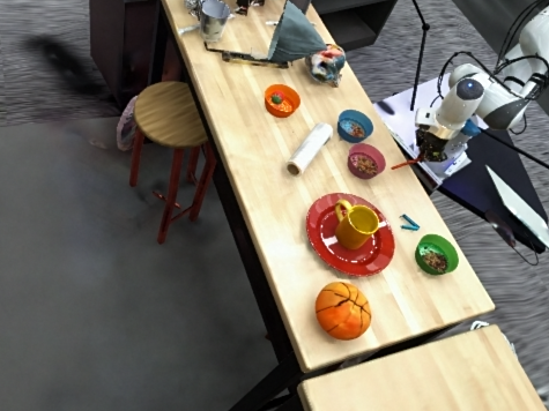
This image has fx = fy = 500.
Can you tell if the orange bowl at x=290, y=94 is closer to the camera than the round orange toy at x=342, y=298? Return JSON.
=> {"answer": false}
From the camera's viewpoint, is the yellow mug at x=348, y=225 closer in than the stool at x=169, y=124? Return JSON.
=> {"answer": true}
What is the true 3D distance from the orange bowl at x=290, y=94 to the yellow mug at x=348, y=225, in feet? Return JSON.
=> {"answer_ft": 1.7}
Find the distance between the tapered container at x=213, y=8 and the camera. (in feet) Return JSON.
=> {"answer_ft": 5.5}
how far the tapered container at x=213, y=8 from the point at x=379, y=331
(in feet) Return JSON.
=> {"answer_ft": 3.8}
How far off is the point at x=83, y=248 from whoever took this picture, in feet? Return JSON.
=> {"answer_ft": 7.2}
What's the camera depth reading for the green bowl at x=451, y=253, in feet? Return JSON.
=> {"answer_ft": 4.8}
Say whether the point at x=253, y=75 is located less than 10 feet from the camera that shot this. Return JSON.
=> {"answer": true}
